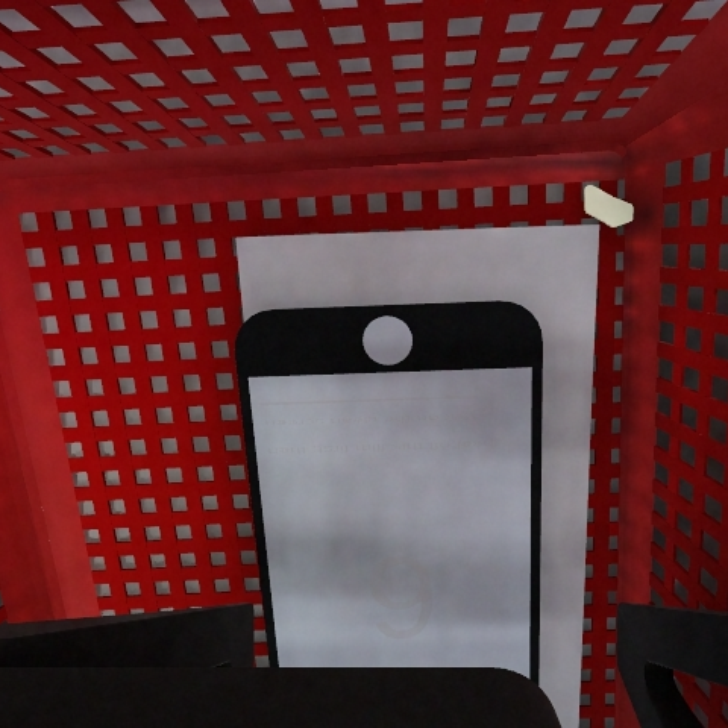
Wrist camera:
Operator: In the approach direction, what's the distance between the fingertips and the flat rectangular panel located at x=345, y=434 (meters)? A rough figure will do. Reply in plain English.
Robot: Ignoring sideways offset, the flat rectangular panel located at x=345, y=434 is ahead of the fingertips along the approach axis by 0.01m.
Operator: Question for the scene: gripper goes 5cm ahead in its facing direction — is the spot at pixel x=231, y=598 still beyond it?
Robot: no
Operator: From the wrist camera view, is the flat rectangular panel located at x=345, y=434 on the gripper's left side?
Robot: yes
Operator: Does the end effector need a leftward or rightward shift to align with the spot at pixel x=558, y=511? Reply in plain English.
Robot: In this image, the spot at pixel x=558, y=511 sits on the gripper's right.
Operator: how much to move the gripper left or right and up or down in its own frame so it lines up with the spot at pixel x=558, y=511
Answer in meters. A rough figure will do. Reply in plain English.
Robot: In the tool frame, pointing the fingers straight at the spot at pixel x=558, y=511 calls for a shift of 0.03m right and 0.02m up.
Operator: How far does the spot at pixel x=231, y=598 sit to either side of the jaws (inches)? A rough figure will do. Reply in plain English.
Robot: The arm's lateral step to align the jaws with the spot at pixel x=231, y=598 is 2in left.
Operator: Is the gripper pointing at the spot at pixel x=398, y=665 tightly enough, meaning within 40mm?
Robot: yes
